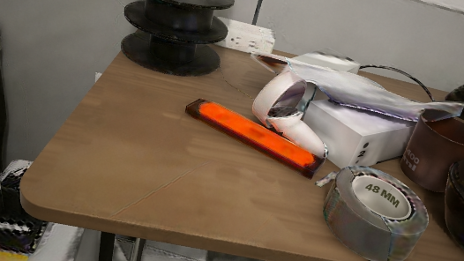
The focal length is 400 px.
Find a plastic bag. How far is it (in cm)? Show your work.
Pixel: (355, 93)
Opposite edges: (267, 69), (456, 116)
Size in the image = sqrt((456 - 267)^2 + (116 - 69)^2) = 195 px
Actual size: about 30.8 cm
Distance from the camera = focal length * actual size / size in the image = 400 * 30.8 / 195 = 63.2 cm
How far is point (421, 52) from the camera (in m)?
1.00
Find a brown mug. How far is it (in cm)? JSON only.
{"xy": [443, 146], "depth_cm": 56.4}
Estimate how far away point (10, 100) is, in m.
1.09
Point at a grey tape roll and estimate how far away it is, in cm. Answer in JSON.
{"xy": [368, 214], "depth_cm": 44.3}
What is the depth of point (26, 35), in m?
1.00
